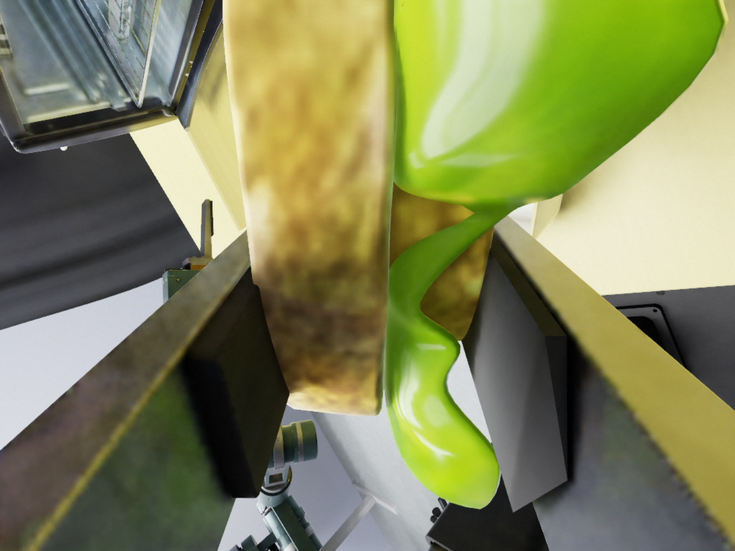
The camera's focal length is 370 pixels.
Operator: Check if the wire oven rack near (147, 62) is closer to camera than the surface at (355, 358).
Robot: no
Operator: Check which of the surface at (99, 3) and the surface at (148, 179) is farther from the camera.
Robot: the surface at (148, 179)
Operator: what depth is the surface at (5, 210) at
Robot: 34.9 inches
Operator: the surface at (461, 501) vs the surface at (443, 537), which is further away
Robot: the surface at (443, 537)
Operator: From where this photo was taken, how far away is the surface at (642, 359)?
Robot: 1.2 inches
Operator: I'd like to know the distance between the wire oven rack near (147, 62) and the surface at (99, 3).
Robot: 6.4 inches
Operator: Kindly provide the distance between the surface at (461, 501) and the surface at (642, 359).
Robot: 2.2 inches
